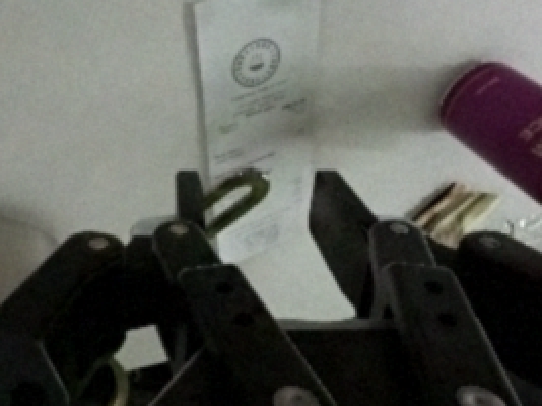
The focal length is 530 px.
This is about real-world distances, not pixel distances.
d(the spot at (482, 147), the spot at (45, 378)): 0.406 m
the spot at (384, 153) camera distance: 0.469 m
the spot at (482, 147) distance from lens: 0.429 m
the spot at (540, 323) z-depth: 0.128 m
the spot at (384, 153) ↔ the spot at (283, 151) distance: 0.110 m
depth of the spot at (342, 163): 0.449 m
